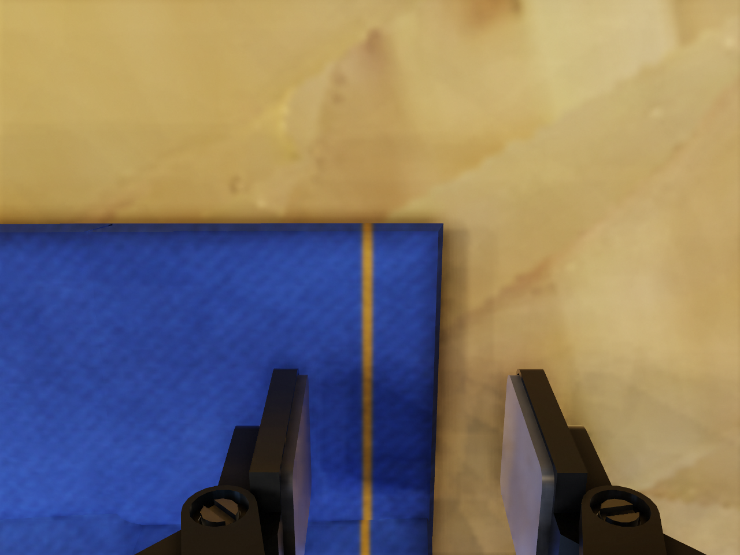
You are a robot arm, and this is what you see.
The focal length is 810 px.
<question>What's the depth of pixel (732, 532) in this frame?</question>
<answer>21.2 centimeters.</answer>
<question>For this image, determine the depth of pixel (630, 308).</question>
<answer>18.9 centimeters.</answer>
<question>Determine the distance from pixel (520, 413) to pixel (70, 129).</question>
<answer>11.1 centimeters.</answer>
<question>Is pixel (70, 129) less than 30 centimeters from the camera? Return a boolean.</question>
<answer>True</answer>
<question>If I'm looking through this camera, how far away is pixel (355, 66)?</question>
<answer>16.9 centimeters.</answer>
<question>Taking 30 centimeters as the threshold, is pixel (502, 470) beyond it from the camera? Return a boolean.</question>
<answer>False</answer>
